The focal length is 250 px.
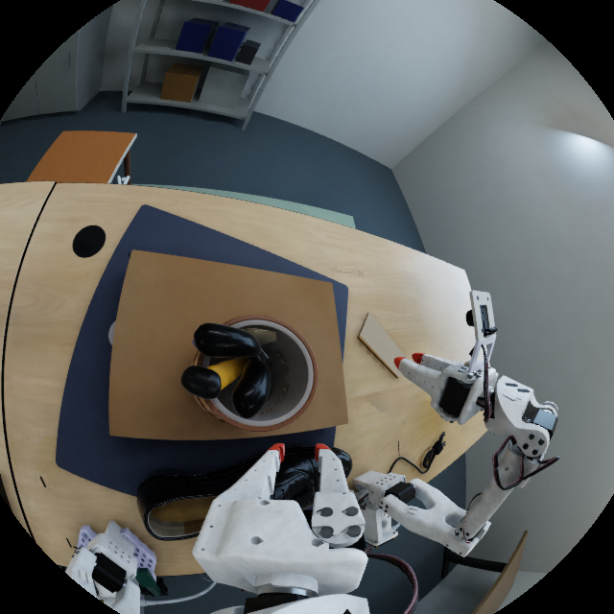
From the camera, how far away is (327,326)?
0.34 m

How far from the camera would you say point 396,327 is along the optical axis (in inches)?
19.30

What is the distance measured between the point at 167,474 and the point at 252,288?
24.3 cm

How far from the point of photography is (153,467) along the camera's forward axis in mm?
209

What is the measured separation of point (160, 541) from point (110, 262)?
1.224 ft

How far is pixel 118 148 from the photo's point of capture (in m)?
0.56

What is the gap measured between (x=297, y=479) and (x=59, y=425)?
0.965ft

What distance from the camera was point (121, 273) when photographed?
262 millimetres

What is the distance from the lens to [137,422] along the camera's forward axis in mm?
183

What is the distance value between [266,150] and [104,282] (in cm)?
178.0

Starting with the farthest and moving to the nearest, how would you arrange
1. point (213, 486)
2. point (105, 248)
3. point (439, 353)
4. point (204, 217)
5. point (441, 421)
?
point (439, 353)
point (441, 421)
point (204, 217)
point (105, 248)
point (213, 486)

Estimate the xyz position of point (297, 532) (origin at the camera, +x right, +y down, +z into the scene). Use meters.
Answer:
(-0.003, 0.080, 0.062)

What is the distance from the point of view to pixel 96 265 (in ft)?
0.81

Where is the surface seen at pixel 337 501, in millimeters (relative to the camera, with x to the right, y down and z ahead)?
(12, 80, 80)

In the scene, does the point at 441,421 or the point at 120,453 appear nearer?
the point at 120,453

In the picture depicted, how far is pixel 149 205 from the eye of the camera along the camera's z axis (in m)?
0.31

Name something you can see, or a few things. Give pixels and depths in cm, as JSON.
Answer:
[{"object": "black round cable hole cover", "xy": [90, 247], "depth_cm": 24.7}]

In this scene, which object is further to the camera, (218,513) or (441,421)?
(441,421)
